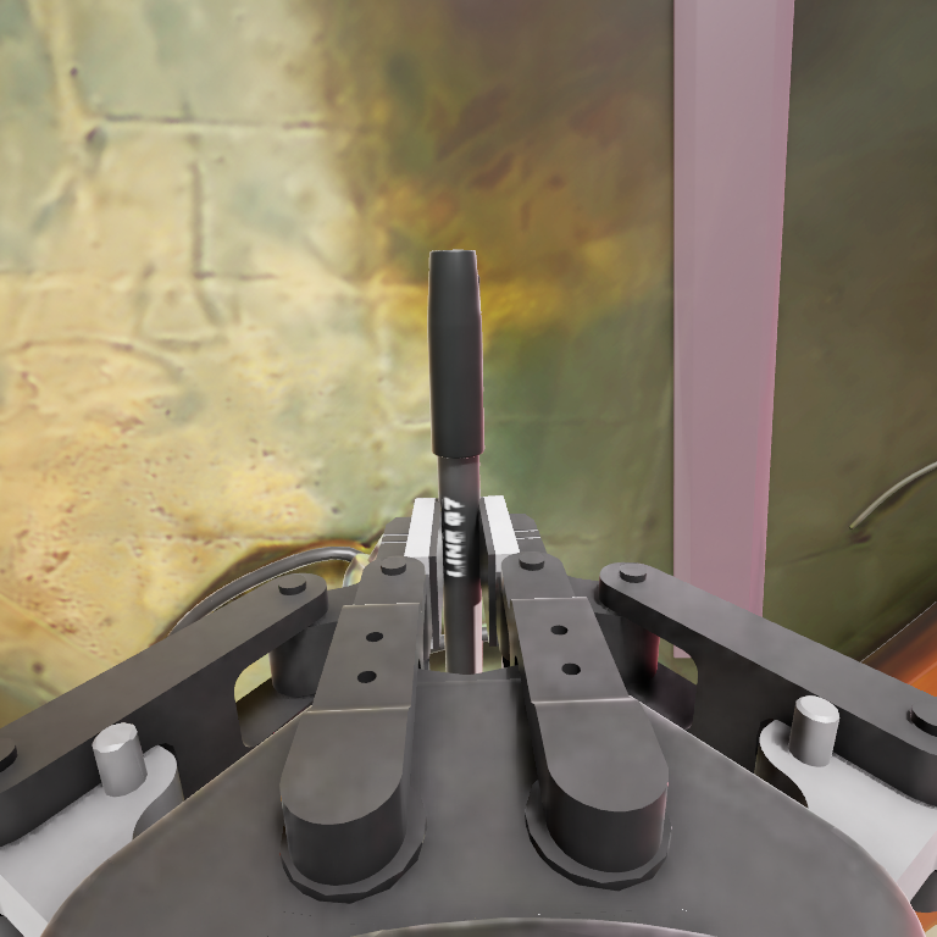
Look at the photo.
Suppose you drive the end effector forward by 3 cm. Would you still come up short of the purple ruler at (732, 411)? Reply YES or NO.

YES

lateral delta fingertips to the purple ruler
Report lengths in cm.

9.6 cm right

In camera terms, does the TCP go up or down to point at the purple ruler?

up

